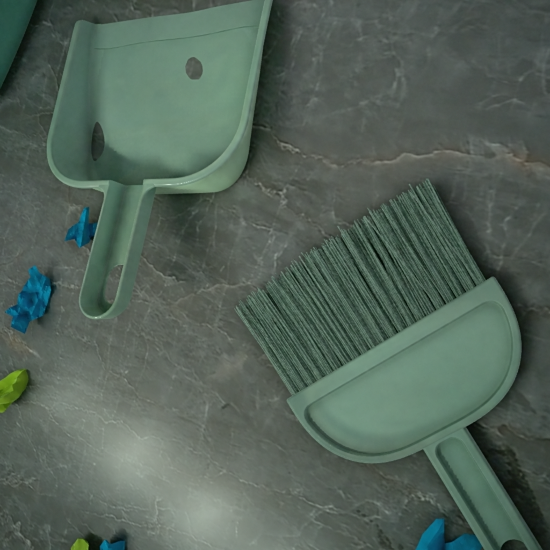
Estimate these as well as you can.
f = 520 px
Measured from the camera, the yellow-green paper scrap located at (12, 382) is 0.351 m away.
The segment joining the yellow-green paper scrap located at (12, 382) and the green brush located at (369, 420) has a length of 0.242 m.
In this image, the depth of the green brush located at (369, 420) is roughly 0.262 m.
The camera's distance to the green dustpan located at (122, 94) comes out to 0.343 m.
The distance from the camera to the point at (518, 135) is 0.255 m.
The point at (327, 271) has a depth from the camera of 0.283 m.
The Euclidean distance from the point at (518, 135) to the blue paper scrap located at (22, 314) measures 0.317 m.
